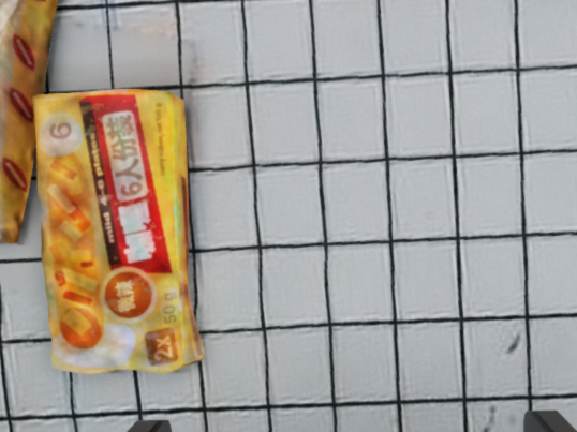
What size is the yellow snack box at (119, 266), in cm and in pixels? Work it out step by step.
Physical size ≈ 15.4 cm
Edge pixels: (105, 90), (128, 369)
Size in pixels = √((128 - 105)² + (369 - 90)²) = 280 px
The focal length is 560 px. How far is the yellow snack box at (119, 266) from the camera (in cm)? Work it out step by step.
Distance = focal length × physical size / size in pixels = 560 × 15.4 / 280 = 30.8 cm
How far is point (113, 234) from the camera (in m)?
0.305
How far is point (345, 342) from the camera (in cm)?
32.8
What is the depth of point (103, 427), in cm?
33.2
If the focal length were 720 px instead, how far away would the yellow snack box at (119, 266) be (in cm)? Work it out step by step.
Distance = focal length × physical size / size in pixels = 720 × 15.4 / 280 = 39.6 cm
